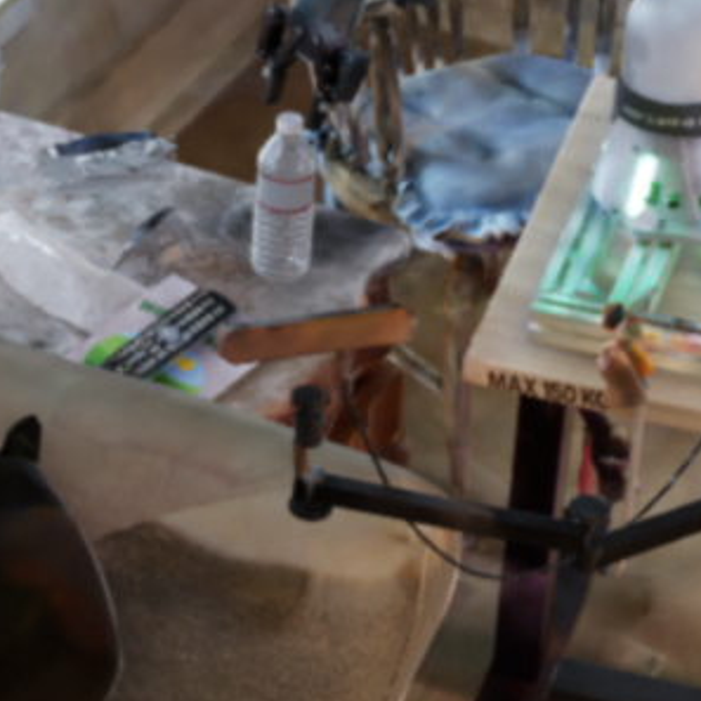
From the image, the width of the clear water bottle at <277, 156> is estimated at 0.2 feet.
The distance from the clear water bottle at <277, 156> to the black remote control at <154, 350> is 0.9 feet.
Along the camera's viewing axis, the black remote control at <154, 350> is 13.0 feet out.
